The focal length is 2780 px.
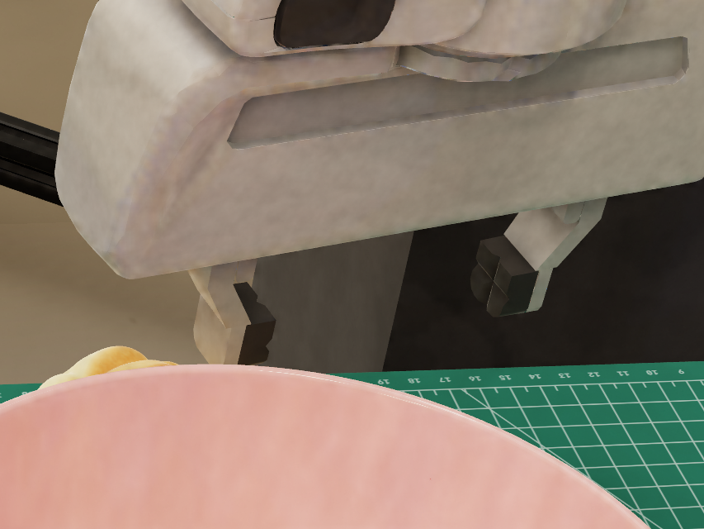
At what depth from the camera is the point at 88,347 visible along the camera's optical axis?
2.144m

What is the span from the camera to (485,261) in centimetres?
80.6

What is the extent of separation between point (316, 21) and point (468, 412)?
0.684ft

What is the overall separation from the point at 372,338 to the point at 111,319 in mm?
1161

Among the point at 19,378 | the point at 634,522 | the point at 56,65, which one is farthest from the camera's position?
the point at 56,65

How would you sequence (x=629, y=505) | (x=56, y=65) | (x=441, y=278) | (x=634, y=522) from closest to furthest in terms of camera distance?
(x=634, y=522)
(x=629, y=505)
(x=441, y=278)
(x=56, y=65)

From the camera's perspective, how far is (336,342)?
3.520 feet

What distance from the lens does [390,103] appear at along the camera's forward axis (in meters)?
0.718

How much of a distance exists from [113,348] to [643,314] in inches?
13.19

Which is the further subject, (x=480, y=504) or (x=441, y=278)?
(x=441, y=278)

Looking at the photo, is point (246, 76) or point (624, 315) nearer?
point (246, 76)

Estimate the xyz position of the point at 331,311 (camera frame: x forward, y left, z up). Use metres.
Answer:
(1.077, 0.008, -0.018)

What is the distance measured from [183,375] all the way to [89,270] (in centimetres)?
156.7

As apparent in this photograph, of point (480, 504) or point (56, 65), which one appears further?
point (56, 65)

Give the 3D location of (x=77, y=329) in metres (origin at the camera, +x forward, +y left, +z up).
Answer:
(2.161, 0.213, -0.050)

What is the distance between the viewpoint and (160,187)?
27.03 inches

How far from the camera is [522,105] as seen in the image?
0.740m

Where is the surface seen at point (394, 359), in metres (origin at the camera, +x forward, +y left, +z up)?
(1.026, -0.016, -0.035)

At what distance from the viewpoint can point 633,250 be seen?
3.383ft

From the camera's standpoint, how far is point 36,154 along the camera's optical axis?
83.52 inches

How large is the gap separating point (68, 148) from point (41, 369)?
1.413 meters

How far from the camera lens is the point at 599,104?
75.5cm

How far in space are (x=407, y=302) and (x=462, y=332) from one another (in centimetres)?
2.9
